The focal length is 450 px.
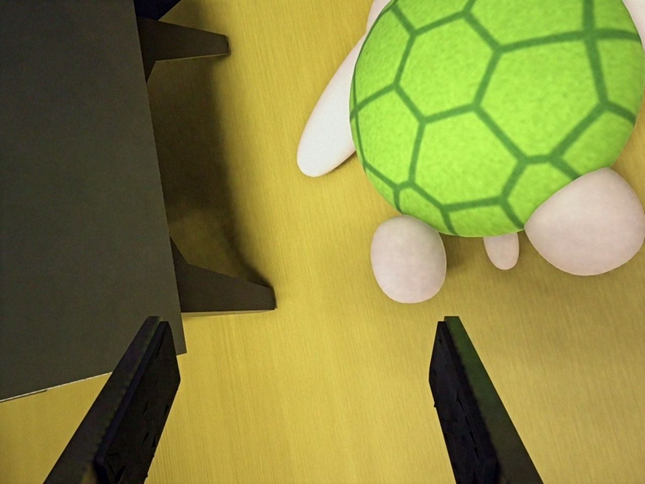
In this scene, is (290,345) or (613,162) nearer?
(613,162)

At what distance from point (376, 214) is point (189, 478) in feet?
1.215

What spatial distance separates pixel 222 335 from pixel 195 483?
0.574 feet

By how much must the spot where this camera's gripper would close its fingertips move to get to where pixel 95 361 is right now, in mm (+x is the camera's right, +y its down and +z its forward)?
(-126, 37, 128)

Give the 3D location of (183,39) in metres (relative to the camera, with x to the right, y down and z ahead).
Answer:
(-0.128, -0.186, 0.412)

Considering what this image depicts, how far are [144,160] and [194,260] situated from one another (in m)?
0.188

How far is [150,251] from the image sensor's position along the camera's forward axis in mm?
307

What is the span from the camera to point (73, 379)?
0.249m

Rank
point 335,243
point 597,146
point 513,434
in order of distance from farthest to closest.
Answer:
point 335,243
point 597,146
point 513,434

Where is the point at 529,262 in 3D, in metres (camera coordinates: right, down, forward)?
(0.135, 0.014, 0.292)

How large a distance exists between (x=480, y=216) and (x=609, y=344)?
0.117 metres

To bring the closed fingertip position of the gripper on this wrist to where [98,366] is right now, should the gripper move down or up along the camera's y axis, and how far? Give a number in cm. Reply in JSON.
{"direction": "down", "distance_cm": 4.0}

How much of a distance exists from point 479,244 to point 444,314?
0.185 ft

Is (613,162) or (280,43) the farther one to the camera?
(280,43)

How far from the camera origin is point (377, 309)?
35.8cm

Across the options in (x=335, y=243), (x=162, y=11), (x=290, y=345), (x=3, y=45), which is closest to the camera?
(x=3, y=45)

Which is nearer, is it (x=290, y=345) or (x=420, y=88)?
(x=420, y=88)

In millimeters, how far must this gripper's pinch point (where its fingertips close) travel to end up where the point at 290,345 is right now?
286

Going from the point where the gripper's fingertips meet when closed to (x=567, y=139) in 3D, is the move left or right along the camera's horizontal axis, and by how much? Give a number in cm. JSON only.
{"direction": "right", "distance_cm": 11.9}

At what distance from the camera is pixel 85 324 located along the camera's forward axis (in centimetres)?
26.1

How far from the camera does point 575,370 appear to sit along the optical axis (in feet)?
0.909

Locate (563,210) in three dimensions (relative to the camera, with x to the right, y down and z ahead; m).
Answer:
(0.118, -0.015, 0.220)

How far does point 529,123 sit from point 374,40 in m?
0.103

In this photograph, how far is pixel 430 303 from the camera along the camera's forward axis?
332 mm

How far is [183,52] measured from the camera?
1.340 feet

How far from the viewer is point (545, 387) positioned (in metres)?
0.287

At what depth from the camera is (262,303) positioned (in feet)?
1.335
